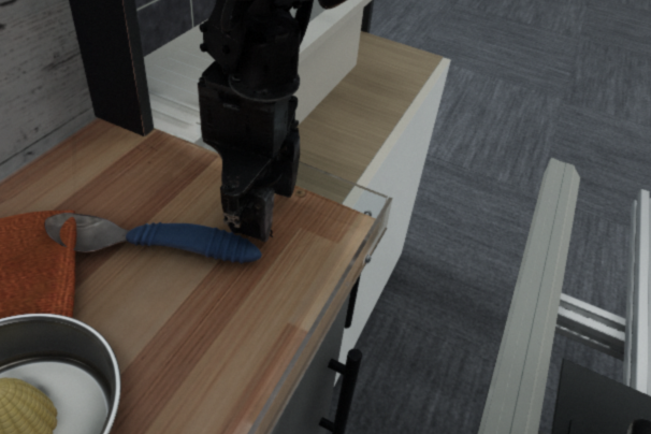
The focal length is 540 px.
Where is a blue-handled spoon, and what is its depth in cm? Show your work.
Position in the image: (191, 237)
Edges: (45, 229), (258, 249)
Span in pixels = sqrt((258 - 45)^2 + (249 - 229)^2) = 214 px
Physical span ≈ 12.9 cm
Distance = focal length * physical span / span in pixels = 540 * 12.9 / 214 = 32.6 cm
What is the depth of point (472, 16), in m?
2.117
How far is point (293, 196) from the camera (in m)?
0.392
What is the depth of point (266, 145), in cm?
30.7
